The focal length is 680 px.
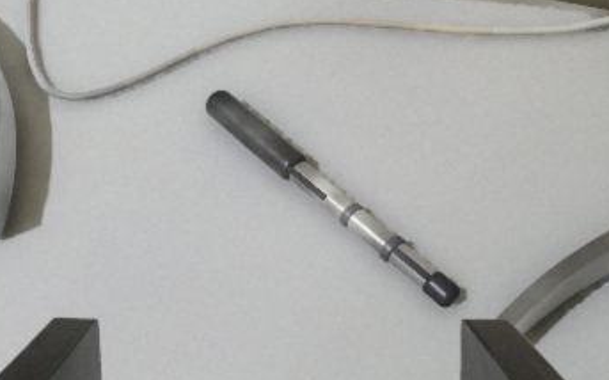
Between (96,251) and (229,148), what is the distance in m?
0.07

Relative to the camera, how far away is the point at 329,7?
0.36 metres

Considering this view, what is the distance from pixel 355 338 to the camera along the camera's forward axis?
0.24m

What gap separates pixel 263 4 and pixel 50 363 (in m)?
0.30

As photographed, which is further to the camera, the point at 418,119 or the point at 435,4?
the point at 435,4

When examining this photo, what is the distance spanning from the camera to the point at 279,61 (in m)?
0.34

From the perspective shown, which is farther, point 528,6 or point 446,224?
point 528,6

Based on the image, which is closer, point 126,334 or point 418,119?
point 126,334

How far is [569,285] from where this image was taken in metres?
0.24

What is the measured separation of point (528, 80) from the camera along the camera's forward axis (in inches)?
12.76

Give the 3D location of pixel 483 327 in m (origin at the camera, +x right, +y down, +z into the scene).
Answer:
(0.028, 0.022, 0.108)

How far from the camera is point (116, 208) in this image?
0.28 metres

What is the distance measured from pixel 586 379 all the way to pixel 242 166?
154 mm

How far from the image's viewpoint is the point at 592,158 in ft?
0.96

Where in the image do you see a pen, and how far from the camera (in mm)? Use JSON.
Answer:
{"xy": [350, 210], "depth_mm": 265}

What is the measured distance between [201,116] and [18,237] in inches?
3.72

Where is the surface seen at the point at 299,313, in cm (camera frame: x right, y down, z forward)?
(-0.2, 4.4, 24.6)

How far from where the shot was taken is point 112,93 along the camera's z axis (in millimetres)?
319
